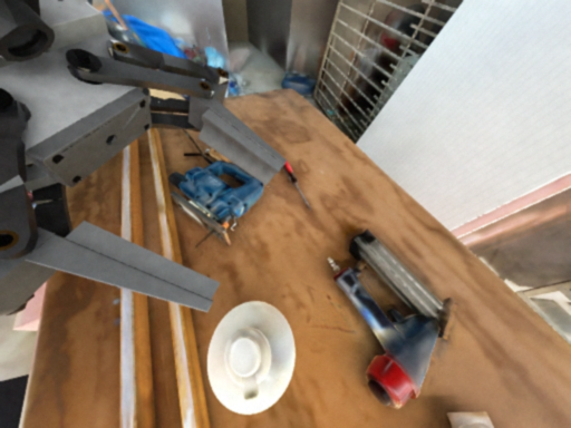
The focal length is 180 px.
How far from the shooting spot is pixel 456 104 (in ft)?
2.65

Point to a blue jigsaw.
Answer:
(213,212)

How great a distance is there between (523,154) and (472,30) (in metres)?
0.58

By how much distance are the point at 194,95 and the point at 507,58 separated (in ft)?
3.82

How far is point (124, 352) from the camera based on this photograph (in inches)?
9.88

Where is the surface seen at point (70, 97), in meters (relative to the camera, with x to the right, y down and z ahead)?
(-0.089, -0.048, 0.075)

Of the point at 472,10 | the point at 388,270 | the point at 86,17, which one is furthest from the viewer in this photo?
the point at 472,10

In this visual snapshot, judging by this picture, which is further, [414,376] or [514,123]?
[514,123]

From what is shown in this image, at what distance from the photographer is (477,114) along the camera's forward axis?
743 millimetres

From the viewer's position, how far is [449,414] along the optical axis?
10.87 inches

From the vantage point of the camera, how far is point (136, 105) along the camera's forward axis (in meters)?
0.09

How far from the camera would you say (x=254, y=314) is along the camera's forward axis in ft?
0.52

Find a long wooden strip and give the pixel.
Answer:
(136,416)

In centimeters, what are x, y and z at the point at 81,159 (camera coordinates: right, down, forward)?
(-8.9, -2.4, 7.9)

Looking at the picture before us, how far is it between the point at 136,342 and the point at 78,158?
0.31 metres

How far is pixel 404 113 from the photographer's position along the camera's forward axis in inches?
40.47

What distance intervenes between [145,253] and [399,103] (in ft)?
4.56

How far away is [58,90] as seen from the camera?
0.07 m

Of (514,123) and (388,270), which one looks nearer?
(388,270)
